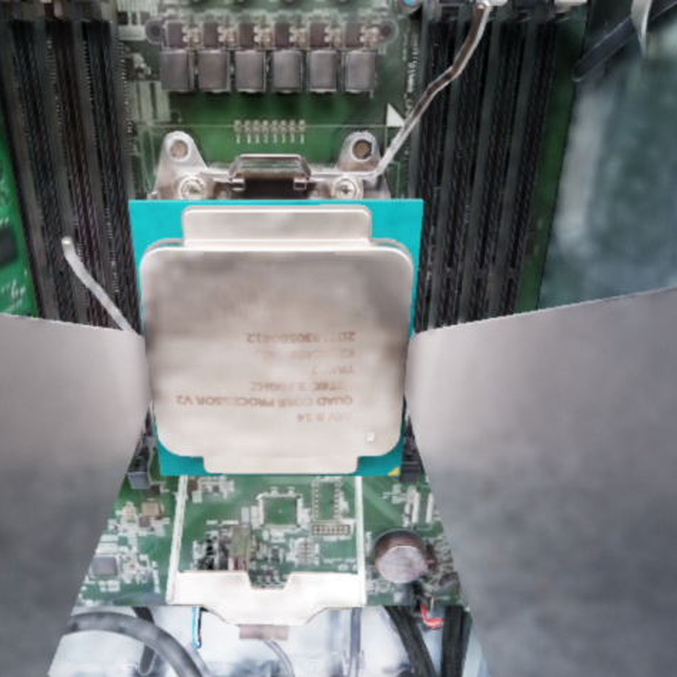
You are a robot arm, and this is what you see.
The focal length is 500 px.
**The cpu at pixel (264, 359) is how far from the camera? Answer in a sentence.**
Looking through the camera, the cpu at pixel (264, 359) is about 8.2cm away.

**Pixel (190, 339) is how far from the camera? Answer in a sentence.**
Looking through the camera, pixel (190, 339) is about 7.9cm away.

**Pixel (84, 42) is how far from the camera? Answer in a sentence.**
Looking through the camera, pixel (84, 42) is about 13.0cm away.

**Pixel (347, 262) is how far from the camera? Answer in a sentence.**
Looking through the camera, pixel (347, 262) is about 7.6cm away.

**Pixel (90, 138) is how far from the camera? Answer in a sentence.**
Looking through the camera, pixel (90, 138) is about 13.7cm away.

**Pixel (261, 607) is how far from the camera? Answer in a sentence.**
Looking through the camera, pixel (261, 607) is about 15.4cm away.

